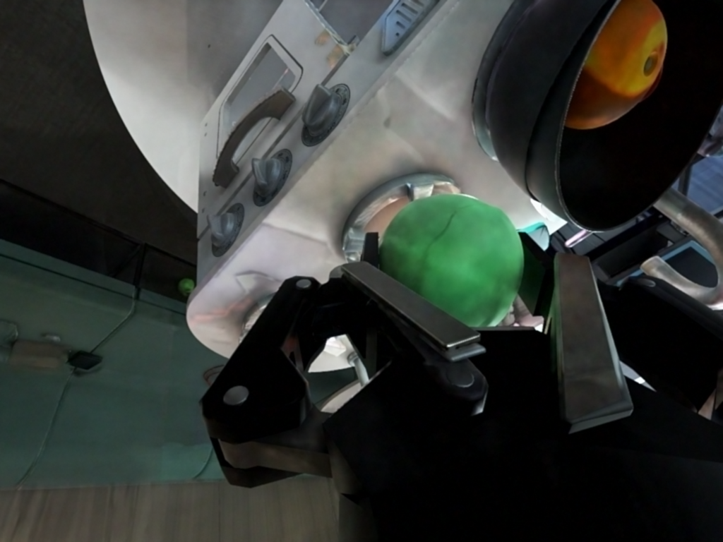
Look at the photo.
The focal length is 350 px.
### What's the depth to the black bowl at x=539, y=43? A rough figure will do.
8 inches

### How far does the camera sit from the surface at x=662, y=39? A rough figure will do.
8 inches

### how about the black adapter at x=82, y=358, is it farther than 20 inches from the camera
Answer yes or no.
Yes

